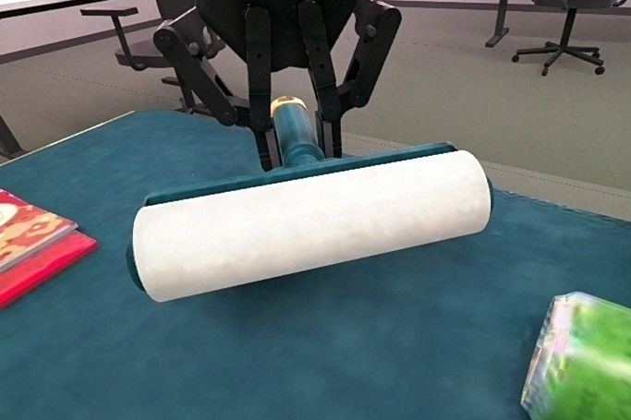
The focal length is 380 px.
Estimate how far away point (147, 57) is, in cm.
179.8
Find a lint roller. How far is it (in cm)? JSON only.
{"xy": [436, 202], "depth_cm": 17.5}
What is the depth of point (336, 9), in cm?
20.2
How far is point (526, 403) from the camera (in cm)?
14.7
